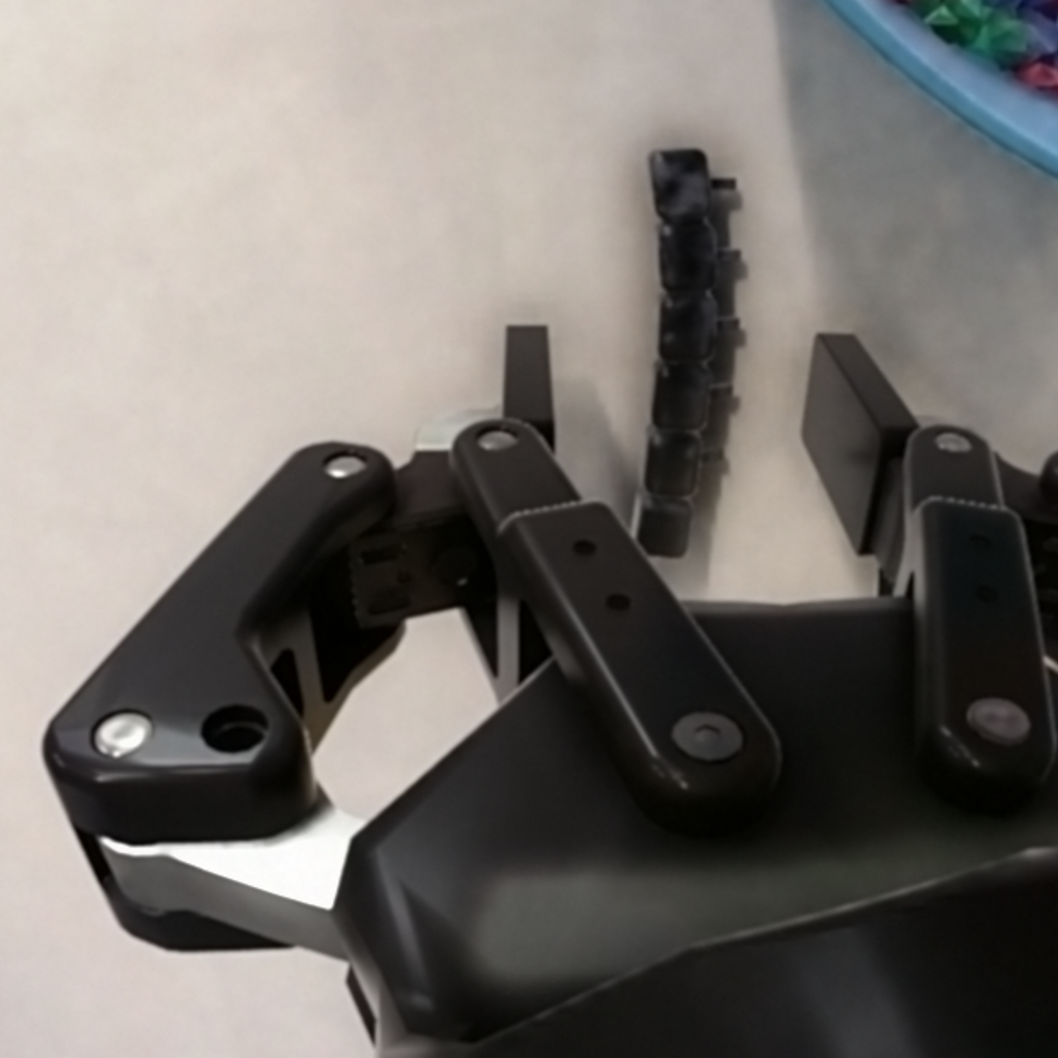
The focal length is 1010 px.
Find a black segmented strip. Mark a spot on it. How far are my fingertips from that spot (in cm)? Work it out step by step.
Where the fingertips would meet: pixel (677, 376), depth ~ 17.2 cm
Black segmented strip: pixel (687, 351), depth ~ 17.0 cm
Forward = object depth - fingertip depth = 17.0 - 17.2 = -0.2 cm
Right of the fingertips ~ 0.1 cm
Down from the fingertips ~ -0.4 cm
Distance = sqrt(forward**2 + right**2 + down**2) = sqrt((-0.2)**2 + 0.1**2 + (-0.4)**2) = 0.5 cm
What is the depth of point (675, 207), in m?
0.162
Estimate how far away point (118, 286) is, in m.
0.176
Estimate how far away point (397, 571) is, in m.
0.121
